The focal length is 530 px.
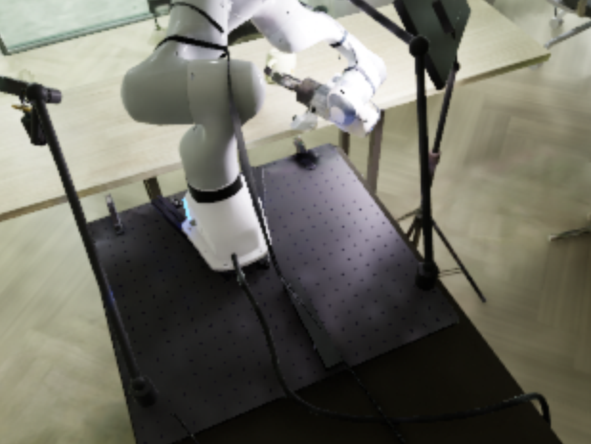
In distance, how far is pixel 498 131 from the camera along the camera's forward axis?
2.619 metres

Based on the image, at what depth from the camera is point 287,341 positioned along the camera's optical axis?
104.5cm

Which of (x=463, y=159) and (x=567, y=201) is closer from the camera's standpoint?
(x=567, y=201)

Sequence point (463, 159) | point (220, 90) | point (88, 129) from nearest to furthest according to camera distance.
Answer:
point (220, 90) → point (88, 129) → point (463, 159)

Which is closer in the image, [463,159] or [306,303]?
[306,303]

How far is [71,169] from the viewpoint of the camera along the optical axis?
5.143ft

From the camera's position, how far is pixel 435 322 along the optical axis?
1058 mm

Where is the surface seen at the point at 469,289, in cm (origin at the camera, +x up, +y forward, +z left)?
(-26.2, 204.5, -66.4)

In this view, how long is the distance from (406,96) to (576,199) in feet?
3.543

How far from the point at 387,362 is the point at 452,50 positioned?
73.6 cm

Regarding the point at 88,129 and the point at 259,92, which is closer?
the point at 259,92

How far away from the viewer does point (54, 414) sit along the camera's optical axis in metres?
1.793

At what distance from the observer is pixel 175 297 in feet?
3.695

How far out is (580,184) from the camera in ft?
7.773

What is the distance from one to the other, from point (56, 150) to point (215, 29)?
36.8cm

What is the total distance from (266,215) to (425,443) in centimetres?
61.0

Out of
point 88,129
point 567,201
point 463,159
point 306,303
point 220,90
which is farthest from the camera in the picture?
point 463,159

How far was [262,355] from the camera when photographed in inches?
40.47

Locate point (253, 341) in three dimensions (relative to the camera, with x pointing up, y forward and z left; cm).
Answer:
(-23.8, 104.8, 8.4)

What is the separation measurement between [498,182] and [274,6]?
1.549 m

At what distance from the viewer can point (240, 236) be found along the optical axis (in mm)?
1098

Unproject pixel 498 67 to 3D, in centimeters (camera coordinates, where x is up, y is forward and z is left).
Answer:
(49.8, 178.2, -65.8)

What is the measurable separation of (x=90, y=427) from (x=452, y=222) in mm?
1599
